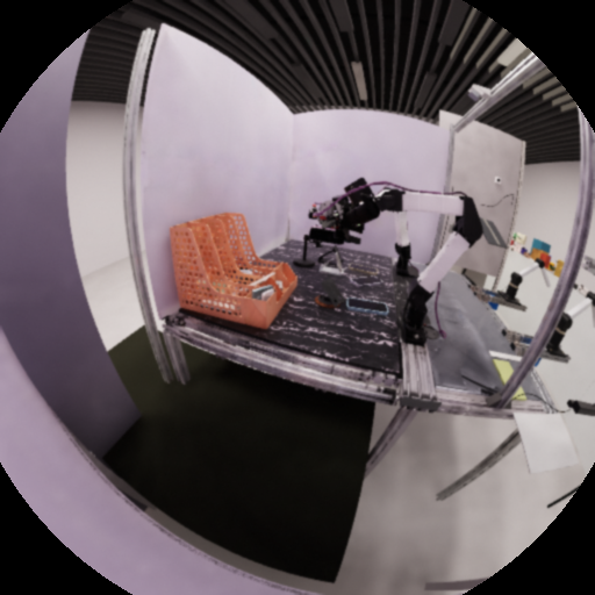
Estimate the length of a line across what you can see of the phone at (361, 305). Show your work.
True size ≈ 15.4 cm
Endpoints: (346, 303), (388, 309)
Size in pixels = sqrt((388 - 346)^2 + (309 - 303)^2) = 42 px
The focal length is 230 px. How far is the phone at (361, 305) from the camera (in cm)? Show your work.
Depth = focal length * true size / size in pixels = 230 * 15.4 / 42 = 84.3 cm
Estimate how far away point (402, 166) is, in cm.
118.9
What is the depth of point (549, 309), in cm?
28.9
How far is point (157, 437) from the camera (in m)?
0.567
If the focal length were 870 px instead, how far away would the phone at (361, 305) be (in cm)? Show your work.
Depth = focal length * true size / size in pixels = 870 * 15.4 / 42 = 319.0 cm
